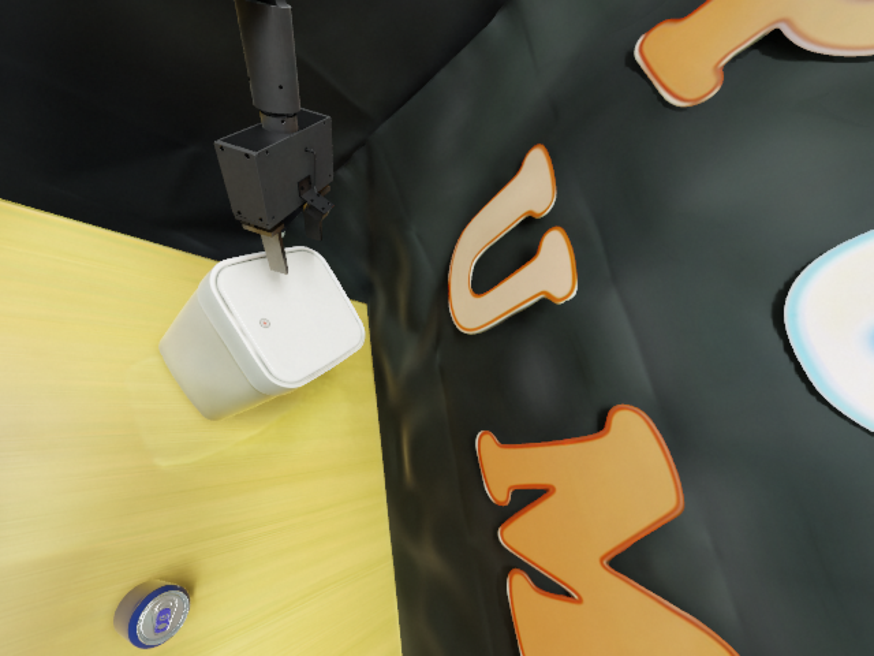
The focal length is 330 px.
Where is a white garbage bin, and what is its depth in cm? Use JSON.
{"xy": [215, 349], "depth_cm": 52.1}
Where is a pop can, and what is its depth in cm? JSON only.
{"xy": [160, 617], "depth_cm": 44.2}
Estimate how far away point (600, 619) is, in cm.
43.5
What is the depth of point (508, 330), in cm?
59.5
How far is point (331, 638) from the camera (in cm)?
68.3
